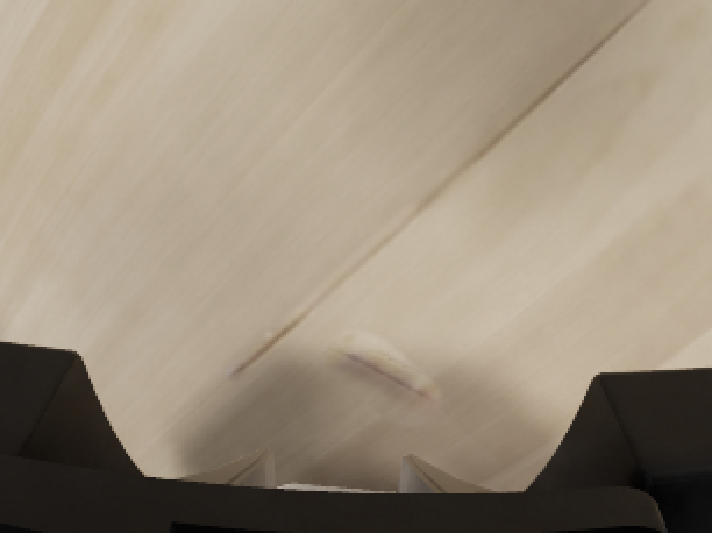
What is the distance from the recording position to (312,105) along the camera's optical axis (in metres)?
0.197

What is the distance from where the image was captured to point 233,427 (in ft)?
0.858

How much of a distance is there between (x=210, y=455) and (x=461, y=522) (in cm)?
25.3

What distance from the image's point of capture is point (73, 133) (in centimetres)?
22.2

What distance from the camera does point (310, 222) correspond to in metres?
0.214

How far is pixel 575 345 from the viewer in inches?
8.29

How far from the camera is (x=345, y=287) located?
221 millimetres

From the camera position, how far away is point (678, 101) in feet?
0.559

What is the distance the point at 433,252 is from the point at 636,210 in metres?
0.061

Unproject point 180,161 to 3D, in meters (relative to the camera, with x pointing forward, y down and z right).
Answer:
(0.216, -0.033, -0.057)

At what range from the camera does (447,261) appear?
0.208 m

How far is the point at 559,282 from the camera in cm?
20.2

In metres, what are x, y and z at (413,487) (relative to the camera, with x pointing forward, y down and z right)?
(0.131, 0.044, 0.011)

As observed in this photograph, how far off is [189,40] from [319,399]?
130 mm

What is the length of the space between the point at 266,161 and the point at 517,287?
0.085 m

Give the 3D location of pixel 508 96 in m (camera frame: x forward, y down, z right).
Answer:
(0.182, -0.046, 0.042)
